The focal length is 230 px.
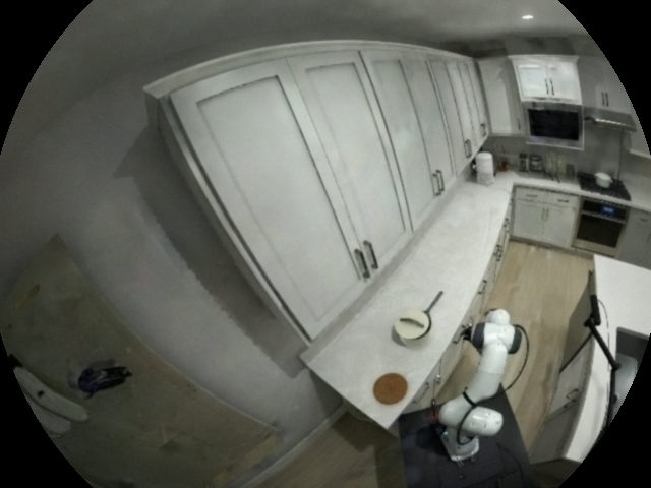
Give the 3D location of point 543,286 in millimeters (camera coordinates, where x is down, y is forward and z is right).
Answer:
(492, 1831, 2545)

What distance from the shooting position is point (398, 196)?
1.056m

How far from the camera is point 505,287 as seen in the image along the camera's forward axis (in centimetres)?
212.5

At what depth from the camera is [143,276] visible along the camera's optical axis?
0.693 m

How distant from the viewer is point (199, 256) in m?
0.836

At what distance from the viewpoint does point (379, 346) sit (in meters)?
1.293

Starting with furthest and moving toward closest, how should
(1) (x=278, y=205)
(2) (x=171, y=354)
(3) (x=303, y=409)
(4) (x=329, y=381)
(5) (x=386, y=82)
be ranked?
(3) (x=303, y=409), (4) (x=329, y=381), (5) (x=386, y=82), (2) (x=171, y=354), (1) (x=278, y=205)

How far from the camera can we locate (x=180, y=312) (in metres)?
0.809

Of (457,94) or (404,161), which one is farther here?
(457,94)

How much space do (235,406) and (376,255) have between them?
3.804 feet

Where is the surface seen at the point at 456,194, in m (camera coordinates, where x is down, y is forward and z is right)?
(-0.568, 2.347, 1.505)

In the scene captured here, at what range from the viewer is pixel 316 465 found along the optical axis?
4.528ft

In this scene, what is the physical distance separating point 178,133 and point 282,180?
0.335 m

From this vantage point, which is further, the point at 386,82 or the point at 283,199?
the point at 386,82

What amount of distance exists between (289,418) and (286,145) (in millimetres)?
1710

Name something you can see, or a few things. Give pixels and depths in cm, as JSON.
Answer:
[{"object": "cupboard door", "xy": [373, 216], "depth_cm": 97.5}, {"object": "white cylinder", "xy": [486, 178], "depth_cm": 222.7}, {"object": "cream saucepan lid", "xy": [405, 326], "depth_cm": 121.0}]

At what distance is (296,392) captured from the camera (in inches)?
52.39

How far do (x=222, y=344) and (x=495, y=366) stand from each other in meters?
1.130
